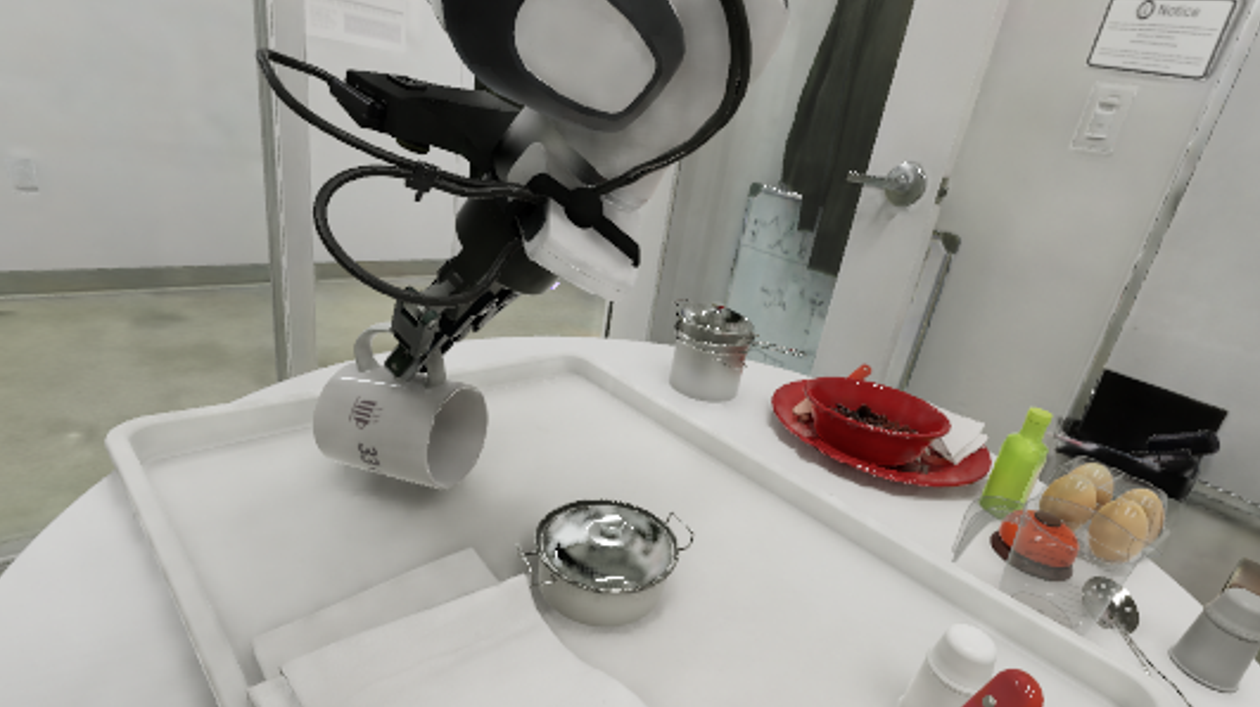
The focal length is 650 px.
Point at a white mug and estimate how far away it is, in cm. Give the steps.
Location: (352, 425)
Edges: (332, 376), (479, 453)
Size in the image = sqrt((479 - 332)^2 + (453 - 376)^2) = 166 px
Physical size: about 12.2 cm
Distance from the camera = focal length * physical size / size in the image = 650 * 12.2 / 166 = 47.8 cm
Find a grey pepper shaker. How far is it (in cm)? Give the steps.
Location: (1237, 641)
Edges: (1196, 682), (1248, 591)
Size in the image = sqrt((1248 - 1196)^2 + (682 - 591)^2) = 105 px
Physical size: about 7.8 cm
Distance from the camera = focal length * physical size / size in the image = 650 * 7.8 / 105 = 48.3 cm
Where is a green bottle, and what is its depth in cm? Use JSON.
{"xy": [1004, 480], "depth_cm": 64.8}
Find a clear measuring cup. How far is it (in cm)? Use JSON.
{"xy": [1059, 553], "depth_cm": 47.3}
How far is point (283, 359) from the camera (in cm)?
145.2
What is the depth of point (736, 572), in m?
0.497
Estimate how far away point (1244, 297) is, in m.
1.120
